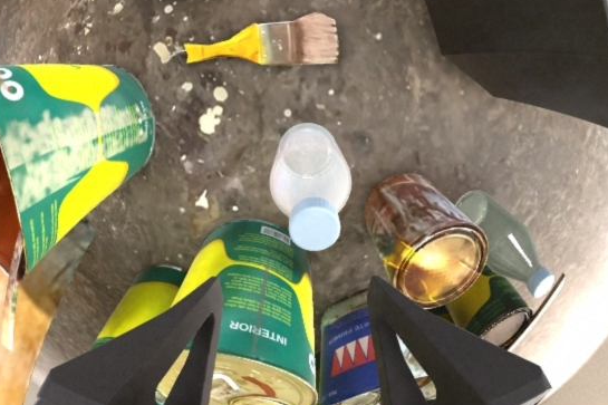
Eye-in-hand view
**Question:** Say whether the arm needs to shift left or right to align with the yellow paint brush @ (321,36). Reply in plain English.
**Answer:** The lateral correction needed for the yellow paint brush is to the right.

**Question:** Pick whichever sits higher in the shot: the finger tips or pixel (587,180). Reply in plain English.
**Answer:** Pixel (587,180) is higher in the shot.

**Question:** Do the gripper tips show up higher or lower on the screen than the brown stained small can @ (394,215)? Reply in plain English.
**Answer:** The gripper tips are lower in the picture.

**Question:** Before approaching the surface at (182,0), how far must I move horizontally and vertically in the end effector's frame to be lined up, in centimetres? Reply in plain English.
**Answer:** To center the surface at (182,0) on the tool axis, the gripper moves 13.0 cm left and 17.8 cm up.

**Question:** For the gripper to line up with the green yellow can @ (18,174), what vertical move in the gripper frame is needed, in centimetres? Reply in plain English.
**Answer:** For the arm to point straight at the green yellow can @ (18,174), its up/down shift in the gripper's own frame is 4.0 cm up.

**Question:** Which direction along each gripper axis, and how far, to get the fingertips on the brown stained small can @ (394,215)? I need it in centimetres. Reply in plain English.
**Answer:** The TCP reaches the brown stained small can @ (394,215) after a tool-frame translation of 10.2 cm right, 5.5 cm down and 15.4 cm forward.

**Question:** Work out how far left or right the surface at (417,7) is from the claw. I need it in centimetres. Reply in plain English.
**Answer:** With respect to the gripper tips, the lateral displacement of the surface at (417,7) is 14.3 cm right.

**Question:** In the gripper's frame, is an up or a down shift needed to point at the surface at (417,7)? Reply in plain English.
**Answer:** To aim directly at the surface at (417,7), the end effector must shift, in its own frame, up.

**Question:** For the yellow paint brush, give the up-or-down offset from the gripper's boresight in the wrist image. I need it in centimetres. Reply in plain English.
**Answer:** The gripper's vertical error to the yellow paint brush, expressed in its own frame, is 12.1 cm up.

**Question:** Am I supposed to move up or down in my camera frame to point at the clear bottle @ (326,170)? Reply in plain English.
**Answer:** In the wrist camera frame, the gripper points at the clear bottle @ (326,170) by going up.

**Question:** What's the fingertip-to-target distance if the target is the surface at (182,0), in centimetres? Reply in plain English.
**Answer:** Measured at the fingertips, my distance to the surface at (182,0) is 32.6 cm.

